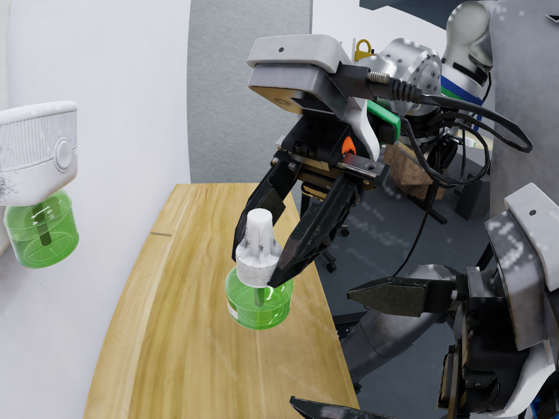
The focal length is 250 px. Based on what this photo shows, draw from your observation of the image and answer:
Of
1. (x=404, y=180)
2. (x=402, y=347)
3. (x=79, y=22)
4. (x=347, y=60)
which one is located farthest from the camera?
(x=404, y=180)

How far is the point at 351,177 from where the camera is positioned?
0.142 meters

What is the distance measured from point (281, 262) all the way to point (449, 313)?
121mm

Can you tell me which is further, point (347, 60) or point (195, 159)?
point (195, 159)

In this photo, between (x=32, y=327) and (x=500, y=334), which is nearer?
(x=500, y=334)

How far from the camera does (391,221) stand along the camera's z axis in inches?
70.20

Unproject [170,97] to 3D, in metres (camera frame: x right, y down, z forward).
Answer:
(-0.275, -0.283, 0.535)

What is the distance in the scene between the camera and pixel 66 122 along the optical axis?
0.079m

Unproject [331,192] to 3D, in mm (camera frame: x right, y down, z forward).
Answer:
(29, -10, 137)

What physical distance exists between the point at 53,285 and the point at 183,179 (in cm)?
61.2

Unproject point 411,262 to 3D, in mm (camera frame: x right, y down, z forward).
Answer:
(831, 332, 1370)

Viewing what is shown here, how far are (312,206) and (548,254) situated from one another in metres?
0.114

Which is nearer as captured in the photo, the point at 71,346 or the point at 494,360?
the point at 494,360

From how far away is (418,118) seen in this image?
0.695ft

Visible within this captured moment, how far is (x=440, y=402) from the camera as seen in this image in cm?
8.4

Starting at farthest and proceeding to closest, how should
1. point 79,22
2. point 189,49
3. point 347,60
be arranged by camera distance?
point 189,49, point 79,22, point 347,60

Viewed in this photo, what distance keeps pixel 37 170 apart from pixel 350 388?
0.306m

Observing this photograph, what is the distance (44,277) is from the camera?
0.476 ft

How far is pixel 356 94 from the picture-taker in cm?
10.6

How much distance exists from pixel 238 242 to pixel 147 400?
209mm

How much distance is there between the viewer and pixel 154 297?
0.294m

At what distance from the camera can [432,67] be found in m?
0.160

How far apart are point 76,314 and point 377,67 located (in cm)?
37.4
